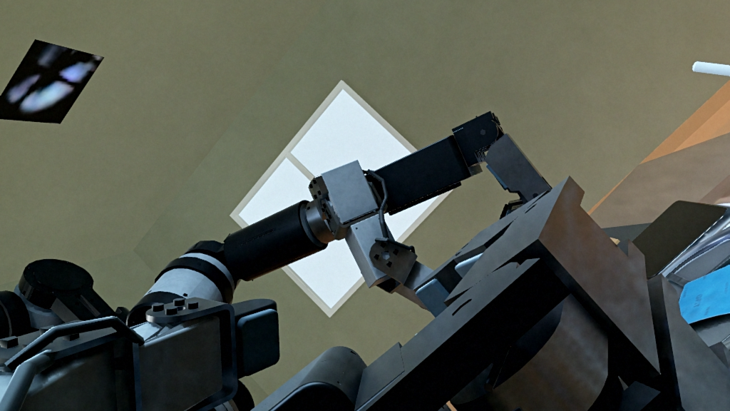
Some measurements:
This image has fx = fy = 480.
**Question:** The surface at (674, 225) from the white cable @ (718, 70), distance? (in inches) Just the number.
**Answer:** 18

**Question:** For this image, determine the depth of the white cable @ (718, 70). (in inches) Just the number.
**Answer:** 7

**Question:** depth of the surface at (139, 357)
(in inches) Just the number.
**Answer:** 6

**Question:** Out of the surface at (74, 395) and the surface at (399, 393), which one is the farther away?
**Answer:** surface at (74, 395)

